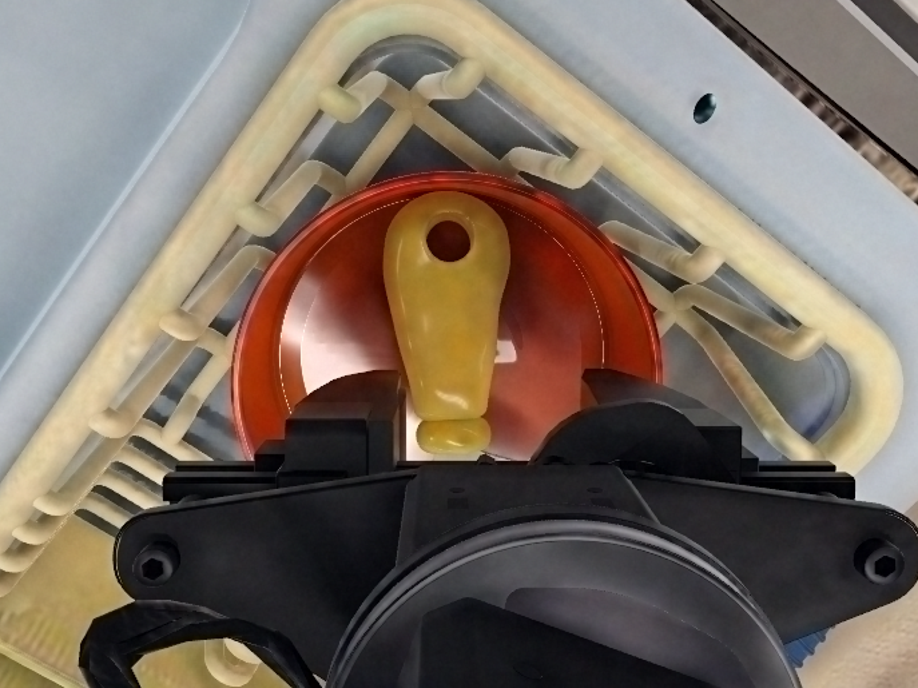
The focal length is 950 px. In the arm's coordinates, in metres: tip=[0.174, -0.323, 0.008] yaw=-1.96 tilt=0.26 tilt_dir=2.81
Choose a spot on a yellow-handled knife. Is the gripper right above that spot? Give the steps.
Yellow-handled knife: at (434, 346)
Spot straight below the gripper: (487, 392)
Gap right in the picture ≈ -0.010 m
Gap up in the picture ≈ 0.010 m
Picture right, in the arm's axes = (cos(yaw), sin(yaw)) = (cos(-1.96), sin(-1.96)) = (-0.379, -0.925)
Picture up, in the arm's axes = (-sin(yaw), cos(yaw)) = (0.925, -0.379)
Move = gap right × picture right + gap up × picture up = -0.010 × (-0.379, -0.925) + 0.010 × (0.925, -0.379) = (0.013, 0.005) m
Target = tip + move = (0.174, -0.323) + (0.013, 0.005) = (0.187, -0.318) m
Distance to move = √(0.013² + 0.005²) = 0.014 m
Lined up (within 0.02 m)? 0.014 < 0.02, so yes
